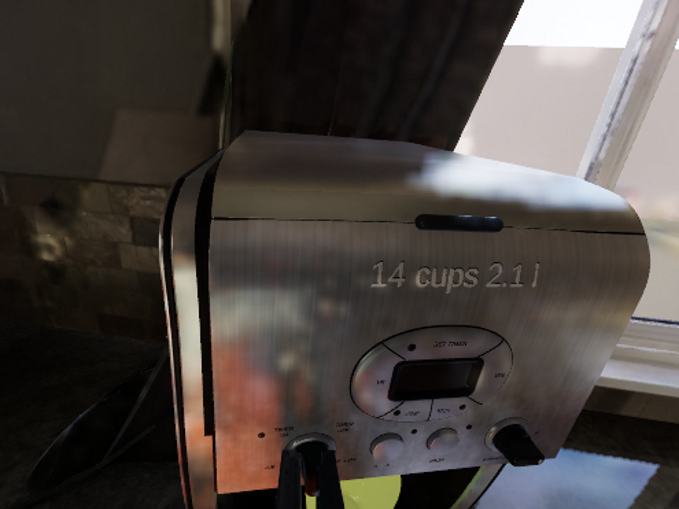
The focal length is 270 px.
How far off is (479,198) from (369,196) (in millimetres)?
39

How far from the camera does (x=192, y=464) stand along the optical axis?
130 mm

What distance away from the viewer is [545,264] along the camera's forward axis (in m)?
0.102

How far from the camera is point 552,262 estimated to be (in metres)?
0.103

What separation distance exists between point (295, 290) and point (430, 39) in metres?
0.338

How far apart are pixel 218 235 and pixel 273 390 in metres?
0.055

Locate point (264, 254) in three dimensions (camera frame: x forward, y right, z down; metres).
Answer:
(0.074, -0.022, 0.000)

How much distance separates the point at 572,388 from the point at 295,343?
12.1 centimetres

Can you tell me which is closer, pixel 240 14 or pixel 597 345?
pixel 597 345

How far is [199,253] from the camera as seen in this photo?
9.1 cm

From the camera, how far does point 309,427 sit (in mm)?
100

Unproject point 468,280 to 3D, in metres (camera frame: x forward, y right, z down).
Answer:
(0.094, 0.040, 0.008)

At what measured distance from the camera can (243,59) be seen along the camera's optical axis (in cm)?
28.6

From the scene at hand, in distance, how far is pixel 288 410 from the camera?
0.095 meters

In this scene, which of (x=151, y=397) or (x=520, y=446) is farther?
(x=151, y=397)

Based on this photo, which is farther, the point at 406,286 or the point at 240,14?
the point at 240,14

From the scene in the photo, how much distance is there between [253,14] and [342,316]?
1.119ft

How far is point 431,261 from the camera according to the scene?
3.50 inches

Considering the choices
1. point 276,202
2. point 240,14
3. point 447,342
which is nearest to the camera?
point 276,202

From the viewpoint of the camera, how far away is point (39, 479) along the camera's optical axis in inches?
9.96

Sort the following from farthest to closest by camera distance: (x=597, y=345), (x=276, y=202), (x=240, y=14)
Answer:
1. (x=240, y=14)
2. (x=597, y=345)
3. (x=276, y=202)

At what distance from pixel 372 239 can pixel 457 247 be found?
0.028 metres

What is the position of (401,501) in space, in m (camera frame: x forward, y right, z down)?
(0.283, 0.058, 0.241)
